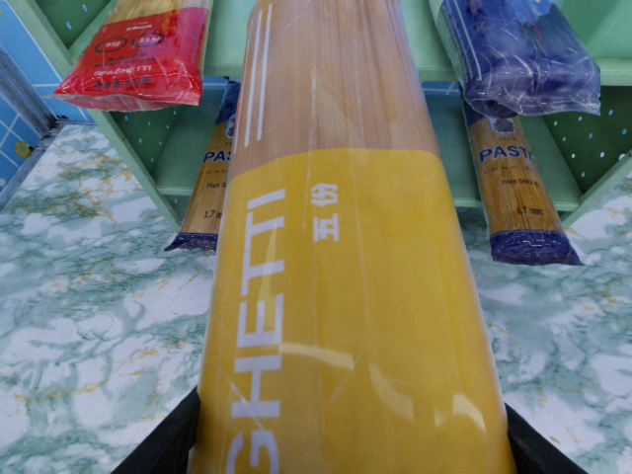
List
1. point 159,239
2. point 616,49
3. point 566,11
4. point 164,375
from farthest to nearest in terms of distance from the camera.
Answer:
point 159,239
point 164,375
point 566,11
point 616,49

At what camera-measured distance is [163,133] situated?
0.408 m

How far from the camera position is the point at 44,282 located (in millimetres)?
448

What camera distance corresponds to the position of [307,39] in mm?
131

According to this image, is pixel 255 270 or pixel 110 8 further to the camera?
pixel 110 8

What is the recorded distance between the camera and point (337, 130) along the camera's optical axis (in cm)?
10.6

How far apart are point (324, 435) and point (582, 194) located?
0.428 meters

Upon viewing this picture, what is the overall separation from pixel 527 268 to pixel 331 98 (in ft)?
1.499

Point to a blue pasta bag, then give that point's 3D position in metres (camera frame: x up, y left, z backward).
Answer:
[499,39], at (0.111, -0.103, -0.179)

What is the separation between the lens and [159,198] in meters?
0.385

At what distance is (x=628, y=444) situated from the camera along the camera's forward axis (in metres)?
0.339

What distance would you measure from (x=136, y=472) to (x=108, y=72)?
208 millimetres

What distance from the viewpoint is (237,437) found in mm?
76

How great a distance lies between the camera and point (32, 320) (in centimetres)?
41.9

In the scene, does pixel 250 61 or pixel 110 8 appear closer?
pixel 250 61

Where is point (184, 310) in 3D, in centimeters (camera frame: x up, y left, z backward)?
(-9.8, 17.5, -42.4)

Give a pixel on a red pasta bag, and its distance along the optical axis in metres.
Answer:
(162,70), 0.188 metres

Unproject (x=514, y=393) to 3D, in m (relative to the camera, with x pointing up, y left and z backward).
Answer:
(-0.179, -0.228, -0.366)

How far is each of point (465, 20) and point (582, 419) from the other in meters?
0.419
